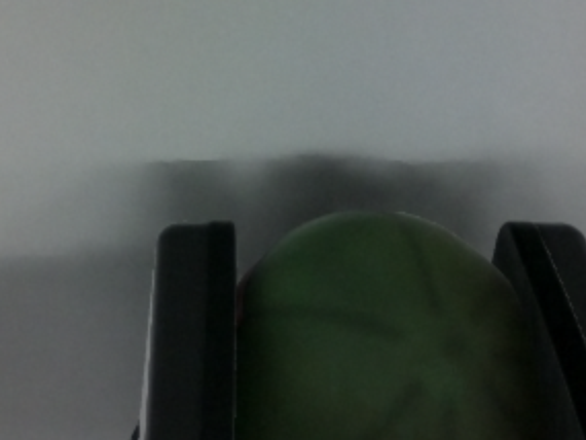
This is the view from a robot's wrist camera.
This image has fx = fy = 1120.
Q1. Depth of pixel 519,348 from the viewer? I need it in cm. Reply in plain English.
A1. I'd say 9.3 cm.

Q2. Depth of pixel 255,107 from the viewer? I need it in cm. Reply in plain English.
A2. I'd say 10.9 cm.

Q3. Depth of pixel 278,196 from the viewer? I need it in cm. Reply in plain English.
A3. I'd say 11.5 cm.

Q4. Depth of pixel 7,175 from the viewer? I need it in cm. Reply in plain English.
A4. I'd say 11.1 cm.

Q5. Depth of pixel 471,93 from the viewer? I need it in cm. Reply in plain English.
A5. I'd say 11.0 cm.

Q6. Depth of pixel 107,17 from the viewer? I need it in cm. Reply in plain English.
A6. I'd say 10.3 cm.

